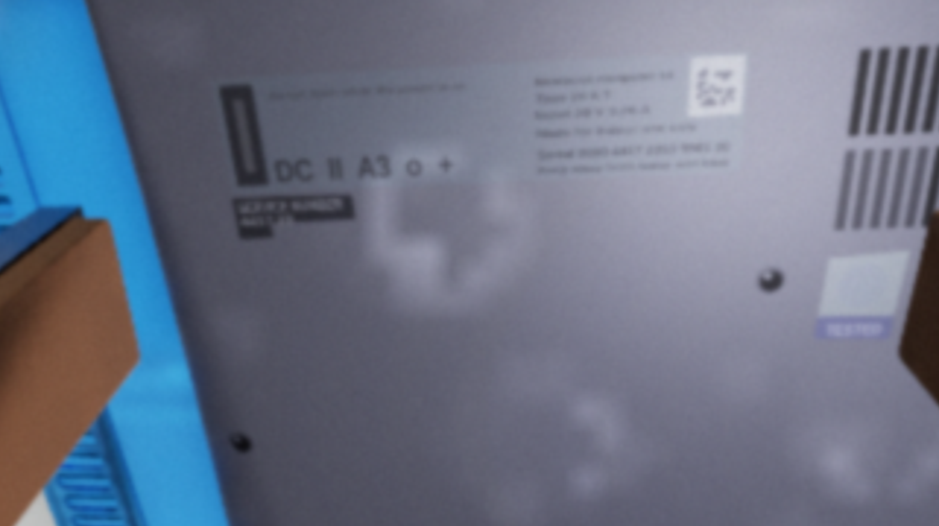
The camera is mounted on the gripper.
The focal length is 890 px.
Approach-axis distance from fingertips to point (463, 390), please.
Point (463, 390) is 118 millimeters ahead.
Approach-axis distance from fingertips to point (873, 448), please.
Point (873, 448) is 116 millimeters ahead.
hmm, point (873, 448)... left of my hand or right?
From what I can see, right.
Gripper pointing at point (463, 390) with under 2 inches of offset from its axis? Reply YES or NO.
NO.
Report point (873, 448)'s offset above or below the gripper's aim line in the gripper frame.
Go 95 millimeters down.
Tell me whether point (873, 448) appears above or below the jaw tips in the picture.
In the picture, point (873, 448) is below the jaw tips.
